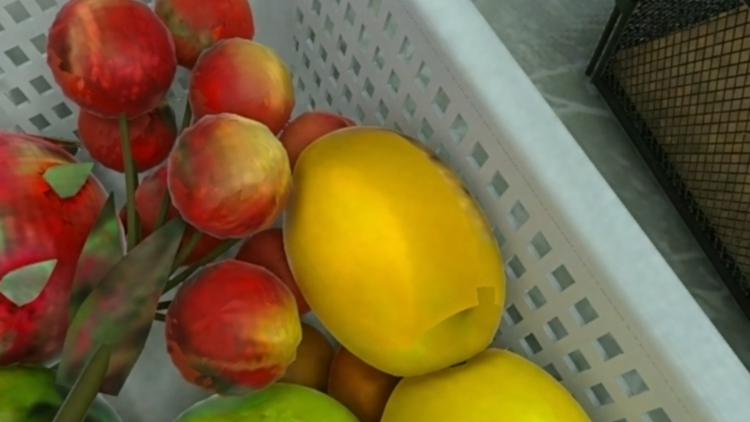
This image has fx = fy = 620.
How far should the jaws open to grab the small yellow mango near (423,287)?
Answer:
8.0 centimeters.
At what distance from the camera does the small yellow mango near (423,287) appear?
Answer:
16.4 centimeters.
